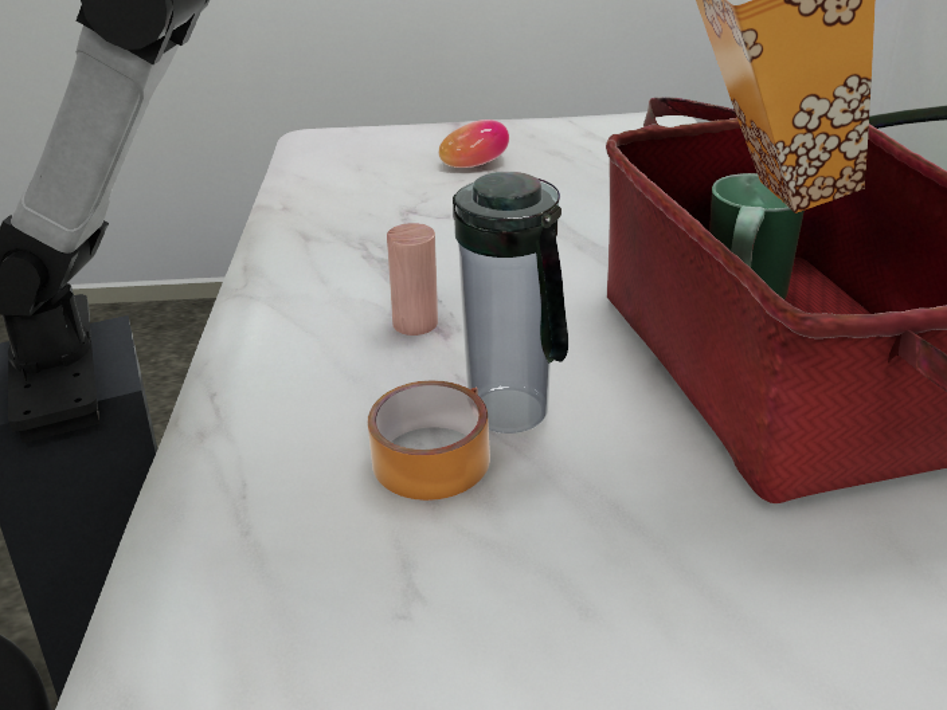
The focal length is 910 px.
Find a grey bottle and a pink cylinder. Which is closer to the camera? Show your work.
Grey bottle: at (523, 232), depth ~ 65.4 cm
Pink cylinder: at (400, 247), depth ~ 83.6 cm
Compare the depths: 65.4 < 83.6
Answer: grey bottle
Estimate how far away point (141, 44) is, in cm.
64.7
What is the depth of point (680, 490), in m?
0.681
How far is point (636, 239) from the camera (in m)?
0.827
